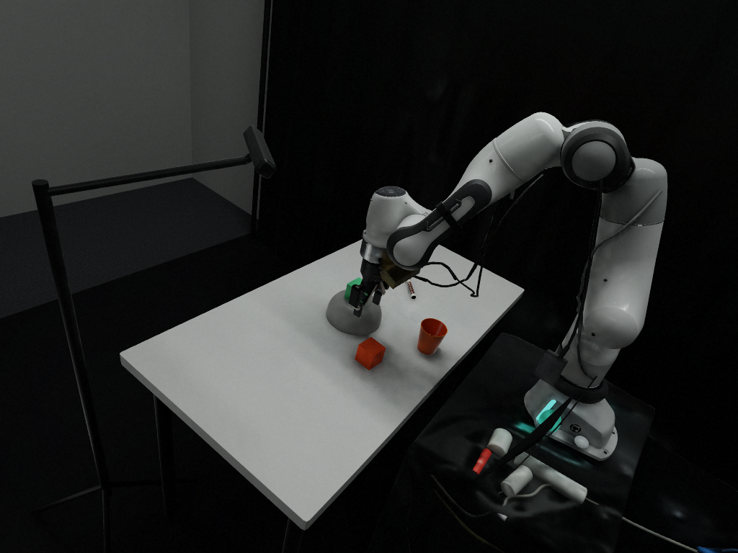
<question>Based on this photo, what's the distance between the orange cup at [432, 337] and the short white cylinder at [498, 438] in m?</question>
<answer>0.34 m</answer>
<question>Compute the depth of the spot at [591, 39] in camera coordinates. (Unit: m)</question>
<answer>1.51 m</answer>
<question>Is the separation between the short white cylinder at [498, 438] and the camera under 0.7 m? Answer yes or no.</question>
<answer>No</answer>
